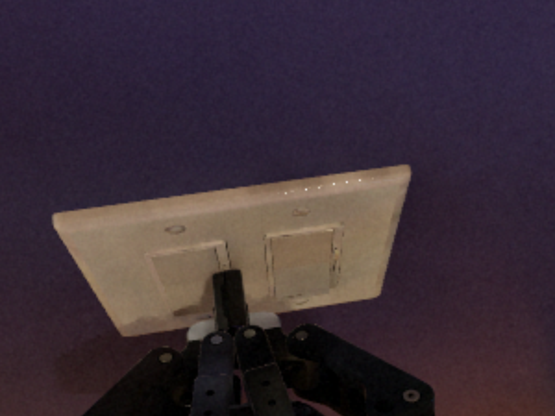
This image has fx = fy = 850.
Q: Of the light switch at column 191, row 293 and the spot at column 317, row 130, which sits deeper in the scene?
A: the light switch at column 191, row 293
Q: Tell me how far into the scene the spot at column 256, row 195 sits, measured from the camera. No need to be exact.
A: about 30 cm
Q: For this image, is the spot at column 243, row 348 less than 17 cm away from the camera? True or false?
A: false
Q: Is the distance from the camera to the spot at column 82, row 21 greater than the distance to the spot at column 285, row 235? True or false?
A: false
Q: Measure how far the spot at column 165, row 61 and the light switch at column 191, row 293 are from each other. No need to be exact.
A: about 15 cm
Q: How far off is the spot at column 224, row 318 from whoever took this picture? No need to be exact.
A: about 31 cm
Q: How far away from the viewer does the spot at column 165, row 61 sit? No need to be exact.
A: about 23 cm
